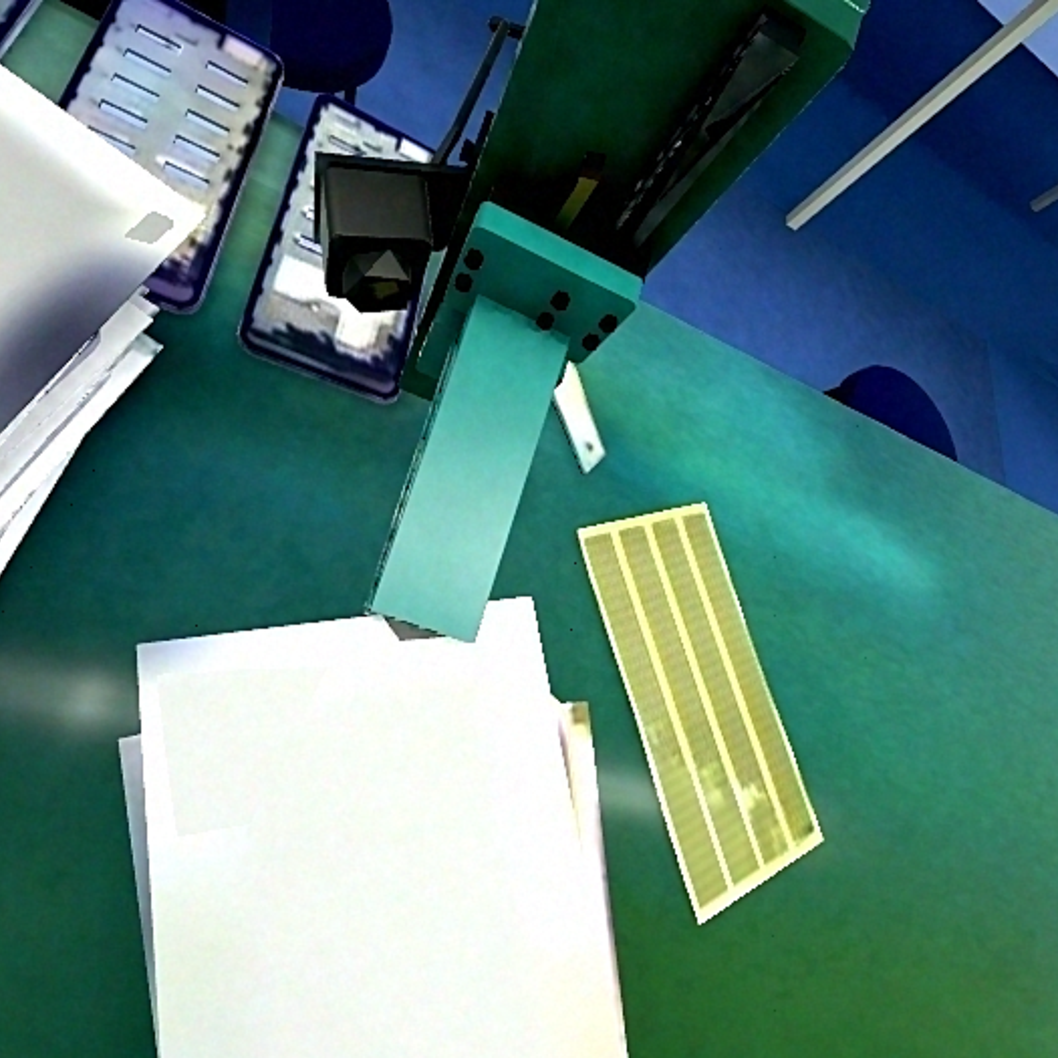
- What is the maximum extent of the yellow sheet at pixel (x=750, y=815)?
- I'd put the yellow sheet at 201 mm.
